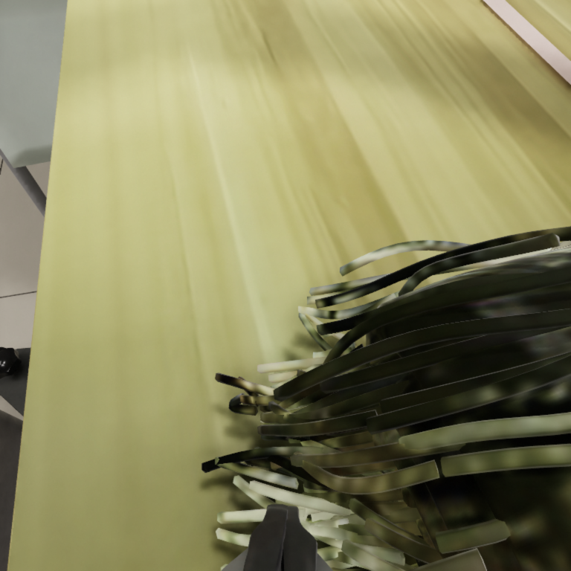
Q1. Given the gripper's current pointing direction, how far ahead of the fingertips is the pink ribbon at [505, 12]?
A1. 33.5cm

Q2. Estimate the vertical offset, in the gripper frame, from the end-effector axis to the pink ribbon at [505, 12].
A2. up by 19.5cm

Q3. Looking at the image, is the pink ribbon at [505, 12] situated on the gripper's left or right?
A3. right

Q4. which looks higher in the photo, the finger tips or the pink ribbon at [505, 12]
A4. the pink ribbon at [505, 12]

